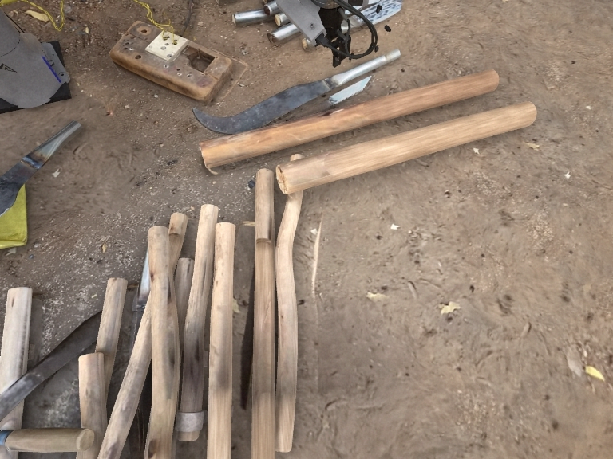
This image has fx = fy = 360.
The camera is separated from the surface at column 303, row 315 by 78.5 centimetres.
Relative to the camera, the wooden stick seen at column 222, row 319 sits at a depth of 65.4 centimetres.
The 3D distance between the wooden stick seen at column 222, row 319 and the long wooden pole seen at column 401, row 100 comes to 72.4 centimetres.
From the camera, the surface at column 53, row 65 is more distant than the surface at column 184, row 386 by 29.9 centimetres.
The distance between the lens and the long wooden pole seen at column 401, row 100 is 96.7 centimetres.
